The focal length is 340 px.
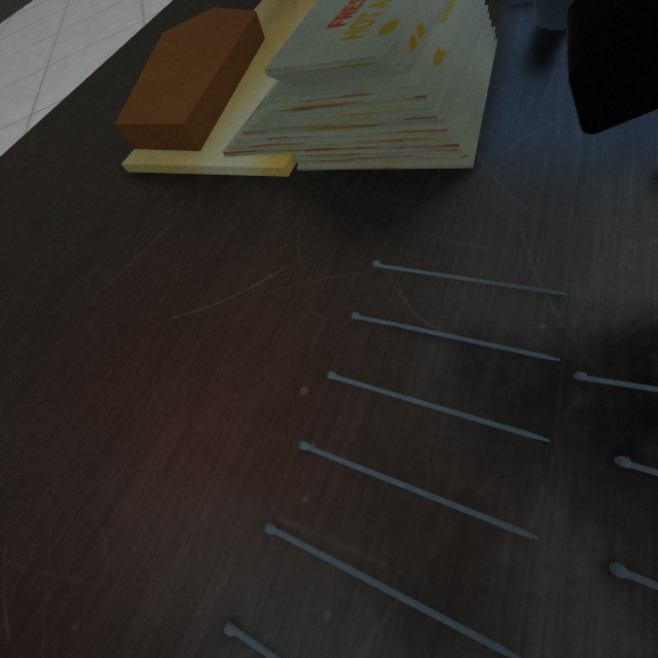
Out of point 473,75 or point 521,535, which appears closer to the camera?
point 521,535

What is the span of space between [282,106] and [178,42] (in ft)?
0.958

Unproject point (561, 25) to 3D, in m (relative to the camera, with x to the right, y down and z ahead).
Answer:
(0.209, -0.273, 0.307)

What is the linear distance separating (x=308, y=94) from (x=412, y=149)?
3.47 inches

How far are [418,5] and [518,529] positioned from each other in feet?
1.025

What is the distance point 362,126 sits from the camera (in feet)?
0.855

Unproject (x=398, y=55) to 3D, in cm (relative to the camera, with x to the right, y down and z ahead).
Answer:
(4.5, -17.9, 22.3)

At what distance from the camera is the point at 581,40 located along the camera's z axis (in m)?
0.094

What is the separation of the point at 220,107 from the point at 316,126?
0.530ft

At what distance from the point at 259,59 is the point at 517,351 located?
458 millimetres

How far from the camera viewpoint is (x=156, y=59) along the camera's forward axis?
0.421 meters

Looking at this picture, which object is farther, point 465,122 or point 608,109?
point 465,122

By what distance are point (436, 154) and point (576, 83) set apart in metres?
0.178

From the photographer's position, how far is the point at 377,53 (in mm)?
210

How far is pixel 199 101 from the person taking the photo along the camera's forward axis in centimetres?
33.7

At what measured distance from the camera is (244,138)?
30.4 cm

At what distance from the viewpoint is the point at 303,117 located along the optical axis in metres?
0.270

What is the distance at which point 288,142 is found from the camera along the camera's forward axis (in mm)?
293

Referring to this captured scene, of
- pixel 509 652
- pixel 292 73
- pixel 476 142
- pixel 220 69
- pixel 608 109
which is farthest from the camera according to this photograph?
pixel 220 69

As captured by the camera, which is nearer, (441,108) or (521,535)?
(521,535)

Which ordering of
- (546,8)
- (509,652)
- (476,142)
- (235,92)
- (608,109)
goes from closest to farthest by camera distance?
1. (608,109)
2. (509,652)
3. (476,142)
4. (546,8)
5. (235,92)

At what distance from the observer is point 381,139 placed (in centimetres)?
26.3

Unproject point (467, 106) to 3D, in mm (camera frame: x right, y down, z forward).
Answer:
(106, -171, 262)
